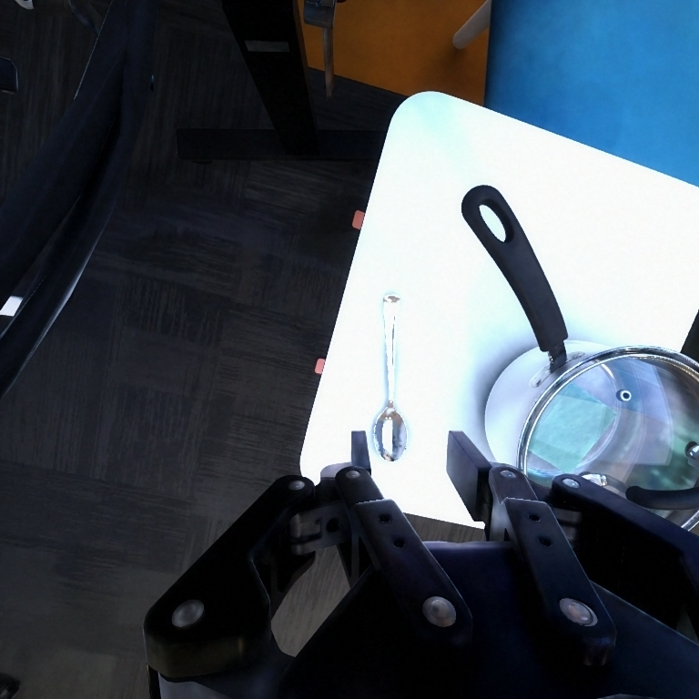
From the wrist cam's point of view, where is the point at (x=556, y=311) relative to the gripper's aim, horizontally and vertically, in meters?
You'd go 0.122 metres right and 0.059 metres up.
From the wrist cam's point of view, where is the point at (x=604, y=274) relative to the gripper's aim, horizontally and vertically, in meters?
You'd go 0.237 metres right and 0.089 metres up.
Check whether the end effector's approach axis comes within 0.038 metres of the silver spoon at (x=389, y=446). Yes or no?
No.
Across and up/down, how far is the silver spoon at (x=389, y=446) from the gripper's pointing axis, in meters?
Aligning the claw with the silver spoon at (x=389, y=446) in the gripper's own frame takes 0.020 metres right and 0.090 metres down.
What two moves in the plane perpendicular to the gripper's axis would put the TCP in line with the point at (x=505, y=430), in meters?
The in-plane displacement from the gripper axis to the point at (x=505, y=430) amounts to 0.116 metres right and 0.049 metres down.
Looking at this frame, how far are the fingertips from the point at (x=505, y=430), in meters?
The fingertips are 0.186 metres from the point at (x=505, y=430).
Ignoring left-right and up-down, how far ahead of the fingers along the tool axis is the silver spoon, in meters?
The silver spoon: 0.191 metres.
